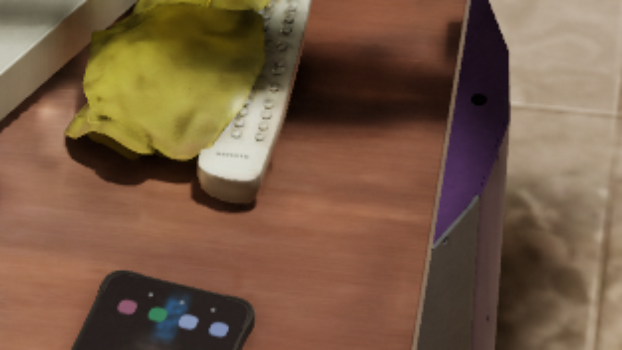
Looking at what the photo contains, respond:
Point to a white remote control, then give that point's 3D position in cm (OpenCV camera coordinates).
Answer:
(243, 174), at (-3.6, -0.1, 226.7)

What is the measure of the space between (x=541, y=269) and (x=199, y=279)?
113.9cm

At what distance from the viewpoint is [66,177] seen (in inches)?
90.39

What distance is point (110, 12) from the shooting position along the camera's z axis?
7.747 ft

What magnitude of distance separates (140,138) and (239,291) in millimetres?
108

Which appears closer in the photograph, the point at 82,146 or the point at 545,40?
the point at 82,146

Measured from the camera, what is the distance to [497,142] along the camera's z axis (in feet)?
9.901

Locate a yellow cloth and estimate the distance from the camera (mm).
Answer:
(215,48), 2316 mm

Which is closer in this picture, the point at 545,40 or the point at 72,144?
the point at 72,144

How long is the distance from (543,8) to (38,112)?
1.292m

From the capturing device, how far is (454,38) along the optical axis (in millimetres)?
2379

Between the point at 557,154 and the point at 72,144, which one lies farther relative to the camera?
the point at 557,154

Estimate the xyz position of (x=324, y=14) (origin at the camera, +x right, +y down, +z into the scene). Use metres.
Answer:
(0.008, -0.090, 2.391)

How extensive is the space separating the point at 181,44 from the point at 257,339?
188 mm

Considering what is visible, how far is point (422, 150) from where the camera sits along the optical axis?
231.6 cm

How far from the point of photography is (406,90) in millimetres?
2349

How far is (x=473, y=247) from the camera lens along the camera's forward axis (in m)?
3.009

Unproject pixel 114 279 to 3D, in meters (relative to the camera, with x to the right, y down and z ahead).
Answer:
(-0.103, 0.055, 2.229)

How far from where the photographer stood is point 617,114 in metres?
3.484
